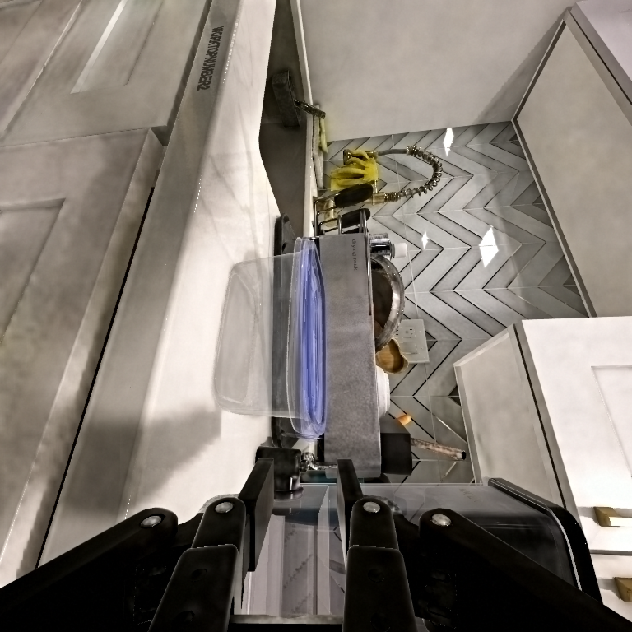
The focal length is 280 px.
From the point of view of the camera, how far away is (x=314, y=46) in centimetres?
84.8

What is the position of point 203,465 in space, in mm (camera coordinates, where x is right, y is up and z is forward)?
(-75, -100, 185)

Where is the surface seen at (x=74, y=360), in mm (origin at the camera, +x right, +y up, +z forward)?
(-146, -27, 167)

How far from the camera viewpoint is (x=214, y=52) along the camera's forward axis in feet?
0.860

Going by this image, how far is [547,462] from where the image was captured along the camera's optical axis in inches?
15.40

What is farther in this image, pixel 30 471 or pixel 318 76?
pixel 318 76

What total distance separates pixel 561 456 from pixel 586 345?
0.169 meters

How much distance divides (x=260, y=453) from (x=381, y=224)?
0.847m

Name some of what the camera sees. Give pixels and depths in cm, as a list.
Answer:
- clear lunchbox [271,291]: 21.2 cm
- purple lunchbox lid [310,432]: 18.7 cm
- gold faucet spout [391,198]: 85.2 cm

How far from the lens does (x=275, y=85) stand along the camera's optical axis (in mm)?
836

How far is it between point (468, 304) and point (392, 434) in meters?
0.619

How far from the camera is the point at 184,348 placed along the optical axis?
169 millimetres

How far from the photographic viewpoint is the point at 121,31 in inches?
13.57

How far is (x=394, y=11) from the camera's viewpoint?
30.58 inches

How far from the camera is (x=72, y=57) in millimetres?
327

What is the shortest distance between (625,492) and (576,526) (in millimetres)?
262

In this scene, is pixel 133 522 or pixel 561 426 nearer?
pixel 133 522

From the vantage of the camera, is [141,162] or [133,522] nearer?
[133,522]
